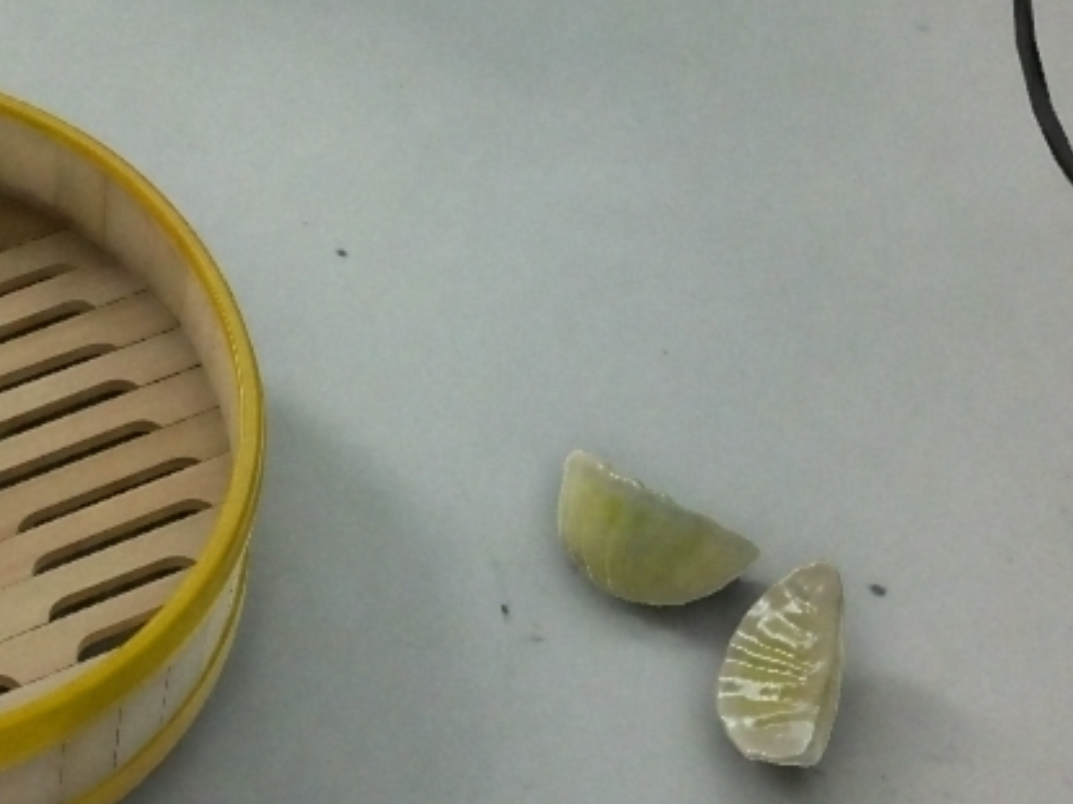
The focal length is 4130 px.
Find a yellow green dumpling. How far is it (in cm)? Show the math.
Location: (800, 639)
Edges: (726, 648), (842, 669)
Apparent size = √((842 − 726)² + (669 − 648)²) = 118 px
True size ≈ 3.1 cm
Distance = focal length × true size ÷ apparent size = 4130 × 3.1 ÷ 118 = 108.5 cm
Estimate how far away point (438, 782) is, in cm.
106.2
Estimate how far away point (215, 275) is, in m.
1.072
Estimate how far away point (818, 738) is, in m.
1.054
